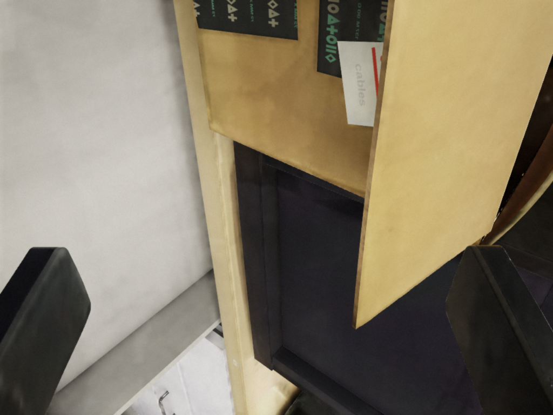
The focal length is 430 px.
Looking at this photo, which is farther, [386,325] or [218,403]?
[218,403]

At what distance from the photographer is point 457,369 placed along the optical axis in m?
0.441

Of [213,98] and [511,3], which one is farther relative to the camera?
[213,98]

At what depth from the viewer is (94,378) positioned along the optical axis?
0.617 meters

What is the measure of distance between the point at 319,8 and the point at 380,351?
396 mm

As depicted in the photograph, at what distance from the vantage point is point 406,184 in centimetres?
16.4

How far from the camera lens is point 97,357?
639 millimetres

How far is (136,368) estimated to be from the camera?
62.8 centimetres

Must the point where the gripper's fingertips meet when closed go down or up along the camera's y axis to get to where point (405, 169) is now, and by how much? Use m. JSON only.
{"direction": "up", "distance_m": 0.021}

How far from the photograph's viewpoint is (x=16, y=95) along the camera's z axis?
1.381ft

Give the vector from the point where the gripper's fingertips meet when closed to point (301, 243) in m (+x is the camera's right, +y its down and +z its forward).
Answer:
(0.031, 0.034, 0.394)

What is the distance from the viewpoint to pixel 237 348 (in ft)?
2.142

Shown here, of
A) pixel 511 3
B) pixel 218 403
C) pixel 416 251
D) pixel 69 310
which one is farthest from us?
pixel 218 403

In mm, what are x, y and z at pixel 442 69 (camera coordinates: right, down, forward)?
(54, -45, 142)

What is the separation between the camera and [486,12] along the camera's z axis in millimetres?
141

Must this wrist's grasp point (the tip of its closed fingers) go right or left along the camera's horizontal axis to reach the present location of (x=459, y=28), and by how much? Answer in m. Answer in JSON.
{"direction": "right", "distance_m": 0.059}

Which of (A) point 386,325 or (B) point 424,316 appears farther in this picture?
(A) point 386,325

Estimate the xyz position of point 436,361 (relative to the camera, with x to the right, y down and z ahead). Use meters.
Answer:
(0.168, 0.161, 0.455)

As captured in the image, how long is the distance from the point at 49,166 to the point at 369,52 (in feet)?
1.252

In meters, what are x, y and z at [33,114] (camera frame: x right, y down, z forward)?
(-0.247, -0.094, 0.441)

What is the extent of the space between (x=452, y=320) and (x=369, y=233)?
6.6 centimetres

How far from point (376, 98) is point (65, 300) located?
0.685ft

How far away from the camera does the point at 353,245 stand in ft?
1.472

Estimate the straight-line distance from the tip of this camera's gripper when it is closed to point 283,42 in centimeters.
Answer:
20.2

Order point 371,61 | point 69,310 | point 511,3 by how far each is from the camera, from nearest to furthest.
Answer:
1. point 69,310
2. point 511,3
3. point 371,61

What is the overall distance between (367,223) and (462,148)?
55mm

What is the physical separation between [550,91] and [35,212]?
0.569m
